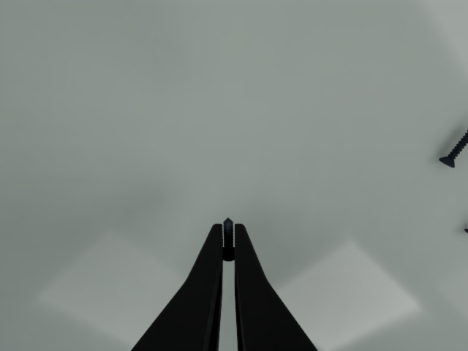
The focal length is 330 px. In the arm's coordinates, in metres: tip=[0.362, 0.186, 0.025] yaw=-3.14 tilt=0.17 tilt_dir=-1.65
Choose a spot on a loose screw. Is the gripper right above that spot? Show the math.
Loose screw: at (461, 145)
Where the gripper would land: (228, 180)
Gap right in the image ≈ 0.102 m
Gap up in the image ≈ 0.020 m
Image right, in the arm's axes = (cos(yaw), sin(yaw)) = (cos(-3.14), sin(-3.14)) = (-1.000, -0.002)
Image up, in the arm's axes = (-sin(yaw), cos(yaw)) = (0.002, -1.000)
Move = gap right × image right + gap up × image up = 0.102 × (-1.000, -0.002) + 0.020 × (0.002, -1.000) = (-0.102, -0.020) m
Goal = tip + move = (0.362, 0.186) + (-0.102, -0.020) = (0.260, 0.166) m
Length of the move = √((-0.102)² + (-0.020)²) = 0.104 m
Lined up (within 0.02 m)? 0.104 ≥ 0.02, so no
